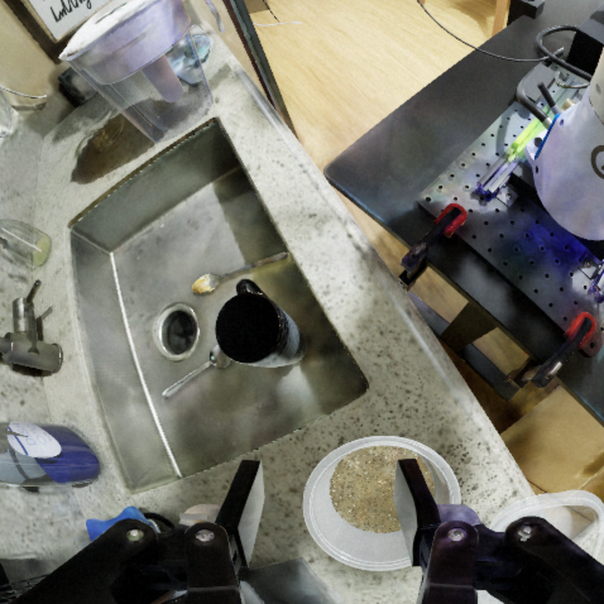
From the camera, how far is the water filter pitcher at [167, 104]? 468 millimetres
Please report the distance between the lens and the clear bowl at [394, 555]. 257 millimetres
At what distance from the camera does the dish soap bottle at [47, 458] appear? 332 millimetres
What depth does the camera see pixel [1, 159] at? 538 millimetres
Depth estimate for the pitcher reservoir at [135, 51], please. 348 millimetres
Say the depth of pixel [140, 380]. 607 millimetres
For my depth test, please say which of pixel [86, 249] and the black mug at [269, 329] is the farther object. Pixel [86, 249]
How far away from the viewer does pixel [595, 187] sit? 229 millimetres
